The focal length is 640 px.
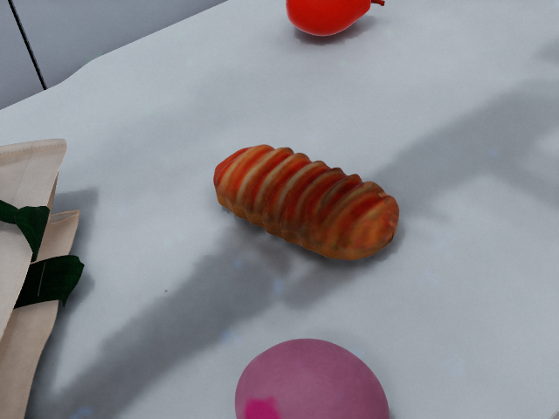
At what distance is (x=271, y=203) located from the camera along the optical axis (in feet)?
1.381

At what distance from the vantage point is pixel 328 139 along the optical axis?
20.71 inches

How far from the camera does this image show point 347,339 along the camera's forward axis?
0.361 metres

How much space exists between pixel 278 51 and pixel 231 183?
10.64 inches

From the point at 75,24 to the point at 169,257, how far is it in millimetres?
381

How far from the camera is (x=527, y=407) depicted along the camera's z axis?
0.313 m

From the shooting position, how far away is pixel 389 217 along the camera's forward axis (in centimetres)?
40.0

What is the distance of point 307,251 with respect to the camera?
1.385ft

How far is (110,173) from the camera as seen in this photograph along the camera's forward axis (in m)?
0.529

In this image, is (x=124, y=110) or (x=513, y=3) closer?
(x=124, y=110)

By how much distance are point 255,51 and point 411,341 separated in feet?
1.369

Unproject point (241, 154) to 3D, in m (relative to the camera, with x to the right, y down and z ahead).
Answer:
(-0.028, -0.041, 0.468)

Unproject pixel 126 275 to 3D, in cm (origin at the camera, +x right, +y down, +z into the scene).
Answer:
(-10.3, 4.4, 42.7)

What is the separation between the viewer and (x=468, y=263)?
39.5cm

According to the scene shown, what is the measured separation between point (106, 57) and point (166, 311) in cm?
42.0

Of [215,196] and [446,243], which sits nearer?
[446,243]

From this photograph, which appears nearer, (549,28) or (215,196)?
(215,196)
